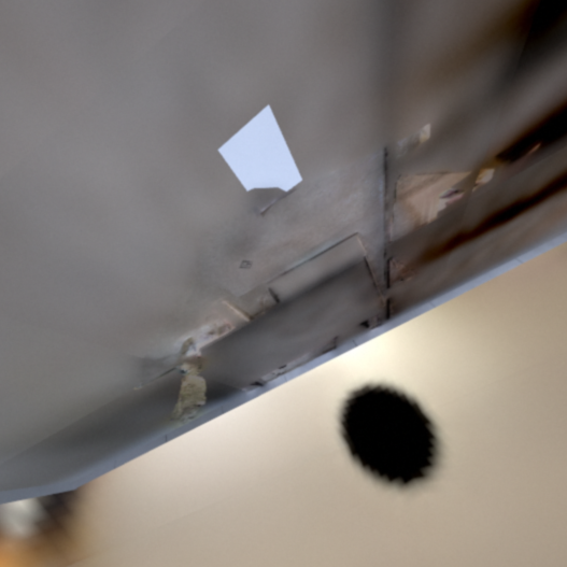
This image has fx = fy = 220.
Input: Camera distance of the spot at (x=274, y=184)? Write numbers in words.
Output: five hundred eighty-three millimetres
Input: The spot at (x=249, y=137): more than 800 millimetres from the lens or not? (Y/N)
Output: N
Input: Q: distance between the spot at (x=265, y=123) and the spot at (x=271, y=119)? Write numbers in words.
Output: fifteen millimetres
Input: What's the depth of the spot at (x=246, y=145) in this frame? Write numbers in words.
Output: four hundred eighty-nine millimetres
